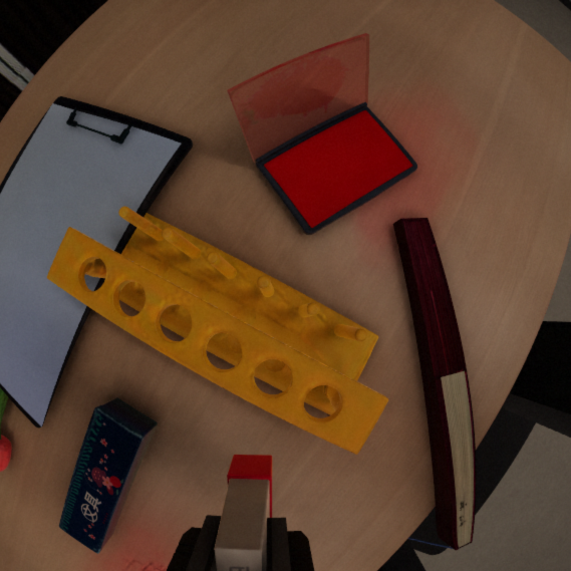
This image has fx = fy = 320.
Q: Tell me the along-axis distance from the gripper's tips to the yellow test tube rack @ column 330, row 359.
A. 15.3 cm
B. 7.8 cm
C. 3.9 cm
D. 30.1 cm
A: A.
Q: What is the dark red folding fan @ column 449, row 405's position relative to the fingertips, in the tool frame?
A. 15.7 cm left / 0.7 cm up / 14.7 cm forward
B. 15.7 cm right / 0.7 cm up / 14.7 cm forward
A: B.
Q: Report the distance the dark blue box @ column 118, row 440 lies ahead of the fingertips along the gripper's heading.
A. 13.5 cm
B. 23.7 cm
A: A.
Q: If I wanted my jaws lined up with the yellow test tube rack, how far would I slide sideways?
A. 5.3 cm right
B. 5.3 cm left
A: A.
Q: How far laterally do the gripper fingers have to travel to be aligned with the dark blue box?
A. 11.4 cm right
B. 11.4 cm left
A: B.
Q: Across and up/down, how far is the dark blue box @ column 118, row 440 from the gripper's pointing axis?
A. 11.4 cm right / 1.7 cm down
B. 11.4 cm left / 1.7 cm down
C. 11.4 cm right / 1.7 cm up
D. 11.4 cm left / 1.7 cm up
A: B.
